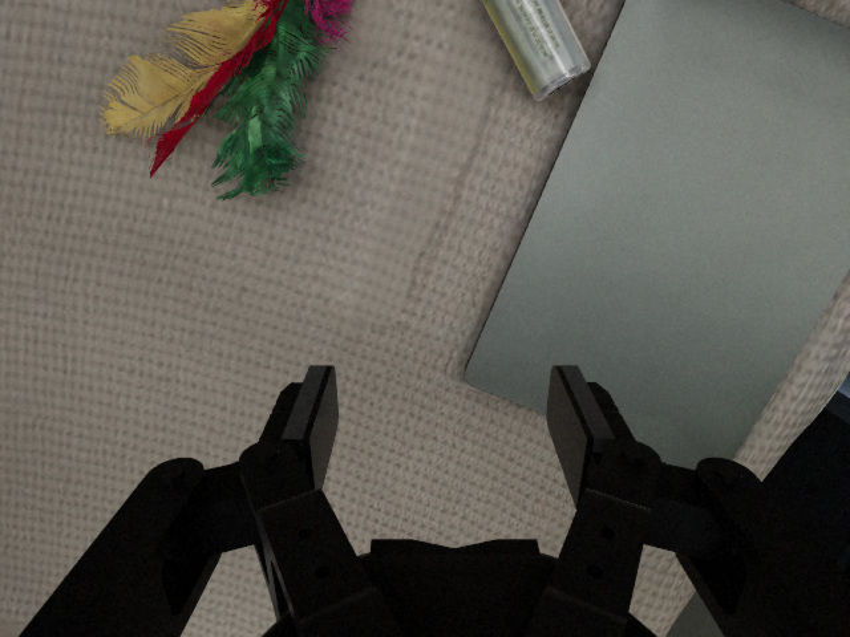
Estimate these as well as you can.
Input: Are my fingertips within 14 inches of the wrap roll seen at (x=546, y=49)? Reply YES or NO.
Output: YES.
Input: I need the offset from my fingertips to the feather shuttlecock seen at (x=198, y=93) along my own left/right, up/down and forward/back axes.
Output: 5.3 inches to the left, 2.9 inches up, 7.7 inches forward.
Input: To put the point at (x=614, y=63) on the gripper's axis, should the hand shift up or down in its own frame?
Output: Up.
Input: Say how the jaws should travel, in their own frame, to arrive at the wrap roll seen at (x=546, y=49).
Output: 2.6 inches to the right, 3.8 inches up, 8.6 inches forward.
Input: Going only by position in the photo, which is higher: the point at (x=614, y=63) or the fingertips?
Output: The point at (x=614, y=63).
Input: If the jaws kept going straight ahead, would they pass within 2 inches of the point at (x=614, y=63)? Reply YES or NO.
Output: NO.
